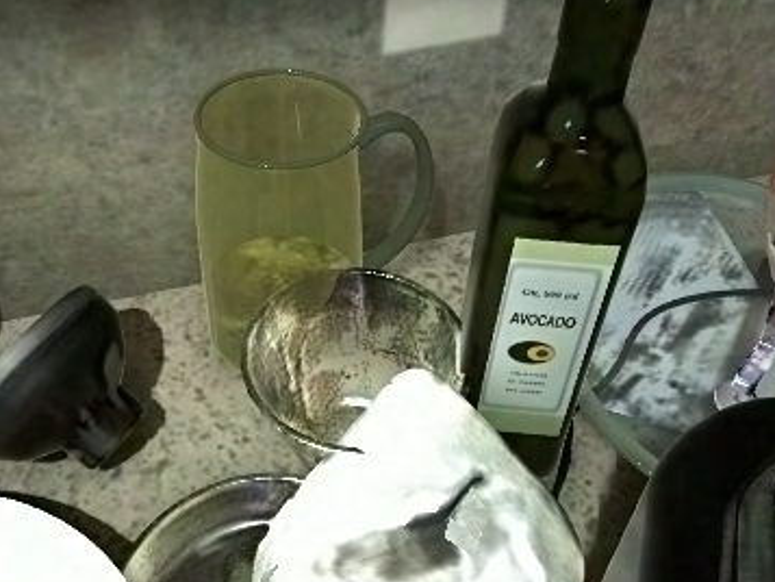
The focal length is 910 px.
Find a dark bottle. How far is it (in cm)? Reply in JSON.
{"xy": [580, 142], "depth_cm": 33.8}
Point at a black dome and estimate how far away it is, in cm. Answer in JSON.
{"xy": [72, 389], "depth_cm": 41.7}
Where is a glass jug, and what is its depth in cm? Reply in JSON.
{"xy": [283, 127], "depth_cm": 49.4}
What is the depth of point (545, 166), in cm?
34.1
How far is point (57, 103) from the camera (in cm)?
44.9
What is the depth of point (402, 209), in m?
0.577
